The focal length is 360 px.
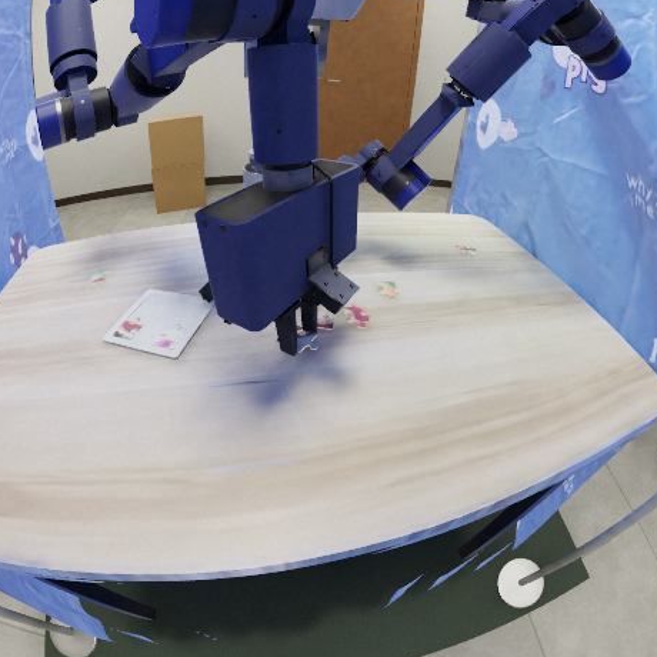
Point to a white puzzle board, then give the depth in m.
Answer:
(186,313), 0.412 m

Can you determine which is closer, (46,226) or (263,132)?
(263,132)

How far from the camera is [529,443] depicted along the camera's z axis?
0.965 ft

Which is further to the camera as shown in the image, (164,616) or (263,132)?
(164,616)

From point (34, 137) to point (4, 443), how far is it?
759 mm

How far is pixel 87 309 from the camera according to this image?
41.2cm

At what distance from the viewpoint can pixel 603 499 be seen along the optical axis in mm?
918

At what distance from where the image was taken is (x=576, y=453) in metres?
0.282

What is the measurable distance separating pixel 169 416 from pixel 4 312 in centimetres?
38.4

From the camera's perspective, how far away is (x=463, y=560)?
0.811m

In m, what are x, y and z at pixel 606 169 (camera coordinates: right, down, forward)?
(0.446, -0.257, 0.413)

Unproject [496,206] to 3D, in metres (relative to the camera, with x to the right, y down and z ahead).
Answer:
(0.387, -0.283, 0.731)

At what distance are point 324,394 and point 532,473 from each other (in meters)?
0.209

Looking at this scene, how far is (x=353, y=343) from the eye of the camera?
1.290ft

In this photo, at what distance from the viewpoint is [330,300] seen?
0.923 feet

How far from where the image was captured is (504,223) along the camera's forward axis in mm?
704

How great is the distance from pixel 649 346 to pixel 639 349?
26 millimetres

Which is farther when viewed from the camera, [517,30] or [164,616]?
[164,616]
